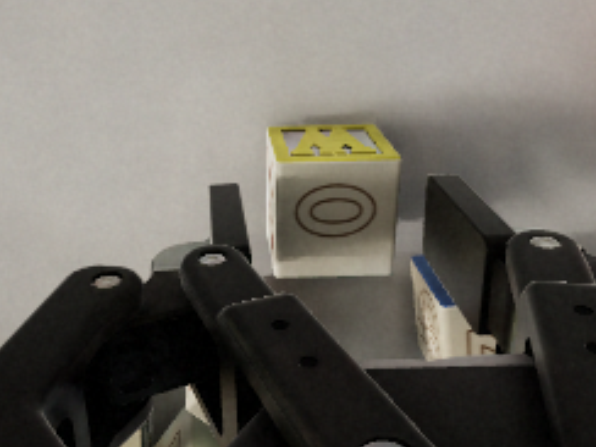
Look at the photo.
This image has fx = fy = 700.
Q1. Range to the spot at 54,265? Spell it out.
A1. Twenty centimetres.

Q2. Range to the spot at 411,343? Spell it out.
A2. Twenty-two centimetres.

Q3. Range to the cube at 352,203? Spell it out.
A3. Seventeen centimetres.

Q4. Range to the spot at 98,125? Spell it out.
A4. Eighteen centimetres.

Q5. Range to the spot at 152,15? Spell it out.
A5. Seventeen centimetres.

